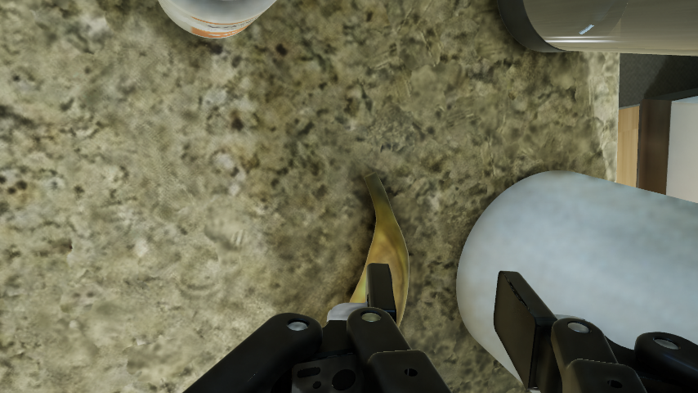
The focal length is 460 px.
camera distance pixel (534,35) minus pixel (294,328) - 14.1cm.
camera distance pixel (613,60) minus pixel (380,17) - 5.5cm.
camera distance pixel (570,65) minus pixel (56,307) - 6.2cm.
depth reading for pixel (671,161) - 151.6cm.
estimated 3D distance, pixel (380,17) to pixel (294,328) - 18.7cm.
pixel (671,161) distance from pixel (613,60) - 149.8cm.
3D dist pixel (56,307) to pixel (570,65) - 32.2cm.
